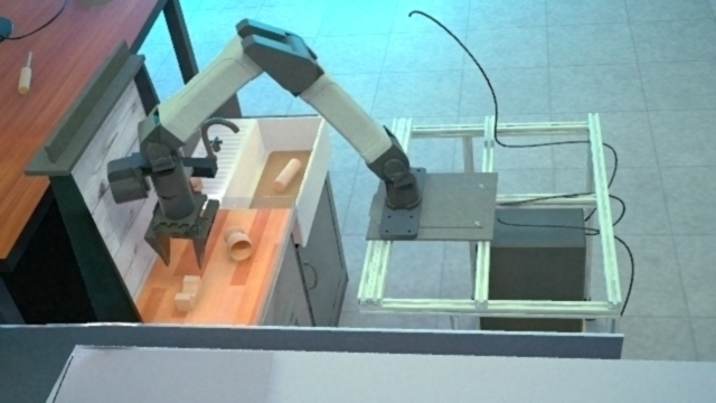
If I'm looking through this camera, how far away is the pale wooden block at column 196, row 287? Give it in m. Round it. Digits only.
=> 1.6
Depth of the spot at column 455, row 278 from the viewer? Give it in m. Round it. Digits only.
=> 2.3
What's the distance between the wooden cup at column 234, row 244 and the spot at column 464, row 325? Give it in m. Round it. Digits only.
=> 0.8
